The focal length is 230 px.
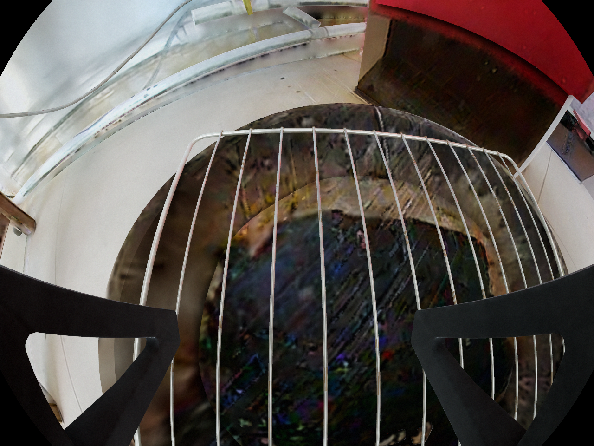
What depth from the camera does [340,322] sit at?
151 mm

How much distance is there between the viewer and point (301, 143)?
19.0 cm

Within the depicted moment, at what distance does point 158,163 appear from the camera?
0.311 m

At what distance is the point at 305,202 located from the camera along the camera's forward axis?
203mm

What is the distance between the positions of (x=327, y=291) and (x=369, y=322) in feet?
0.128

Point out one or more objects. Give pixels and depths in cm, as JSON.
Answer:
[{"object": "wire rack", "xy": [229, 133], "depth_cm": 16.1}, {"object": "grey cable", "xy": [81, 96], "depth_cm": 21.0}]

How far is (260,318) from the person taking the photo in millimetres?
155

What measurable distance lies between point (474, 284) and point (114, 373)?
0.276 metres

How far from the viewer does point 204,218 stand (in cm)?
16.3

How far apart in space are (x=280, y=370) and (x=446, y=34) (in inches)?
16.67

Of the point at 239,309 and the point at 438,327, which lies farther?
the point at 239,309

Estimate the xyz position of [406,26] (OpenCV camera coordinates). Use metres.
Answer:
(0.170, -0.304, 0.231)

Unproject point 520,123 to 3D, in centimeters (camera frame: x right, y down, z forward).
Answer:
(27.4, -12.2, 16.2)

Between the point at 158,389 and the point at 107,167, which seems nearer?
the point at 158,389

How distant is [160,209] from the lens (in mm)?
132

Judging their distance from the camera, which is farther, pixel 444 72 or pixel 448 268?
pixel 444 72

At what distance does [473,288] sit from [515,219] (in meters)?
0.085

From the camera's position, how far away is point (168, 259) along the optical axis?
13.9cm
